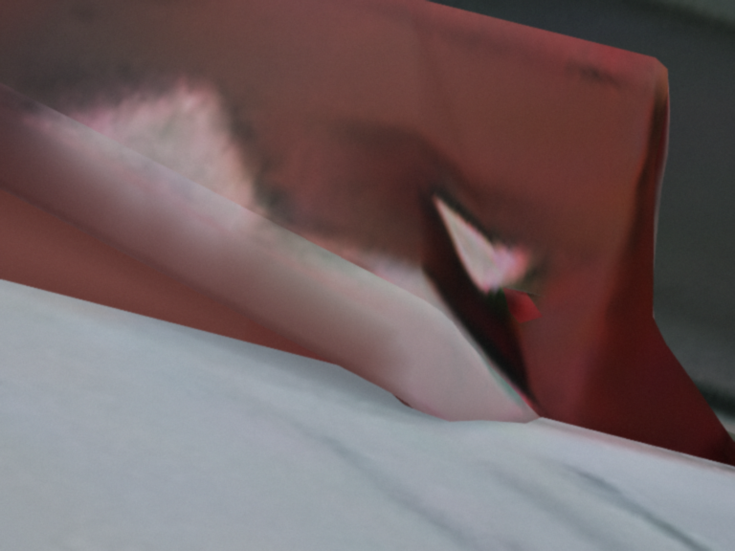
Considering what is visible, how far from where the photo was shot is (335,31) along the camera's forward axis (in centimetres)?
28.1

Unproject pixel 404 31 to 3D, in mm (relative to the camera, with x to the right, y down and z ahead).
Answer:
(6, -42, 285)

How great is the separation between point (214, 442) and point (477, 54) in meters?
0.097

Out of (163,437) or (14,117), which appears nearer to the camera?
(163,437)

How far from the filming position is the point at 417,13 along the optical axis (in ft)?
0.949

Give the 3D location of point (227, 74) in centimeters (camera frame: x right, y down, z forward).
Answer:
(-2.3, -3.3, 27.1)

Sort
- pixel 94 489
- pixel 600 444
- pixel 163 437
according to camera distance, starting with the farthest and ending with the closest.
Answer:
pixel 600 444 → pixel 163 437 → pixel 94 489

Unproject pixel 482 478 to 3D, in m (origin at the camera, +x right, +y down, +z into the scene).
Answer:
(0.017, 0.029, 0.241)

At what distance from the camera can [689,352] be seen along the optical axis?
0.376 metres

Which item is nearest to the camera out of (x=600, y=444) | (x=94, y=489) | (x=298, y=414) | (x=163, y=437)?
(x=94, y=489)

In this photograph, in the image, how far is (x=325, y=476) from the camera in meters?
0.225

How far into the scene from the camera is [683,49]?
1.190ft

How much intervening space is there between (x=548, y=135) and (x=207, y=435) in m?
0.093

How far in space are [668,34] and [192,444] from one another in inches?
7.16

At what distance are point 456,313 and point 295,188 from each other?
3.2 centimetres

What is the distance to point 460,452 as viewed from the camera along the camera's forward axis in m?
0.248

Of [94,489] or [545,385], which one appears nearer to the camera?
[94,489]

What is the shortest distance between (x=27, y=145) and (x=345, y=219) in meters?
0.051

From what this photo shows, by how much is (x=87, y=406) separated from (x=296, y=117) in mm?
68

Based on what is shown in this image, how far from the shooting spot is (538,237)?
0.284 meters

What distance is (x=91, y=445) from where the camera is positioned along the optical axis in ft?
0.699

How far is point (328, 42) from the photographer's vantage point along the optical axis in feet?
0.918
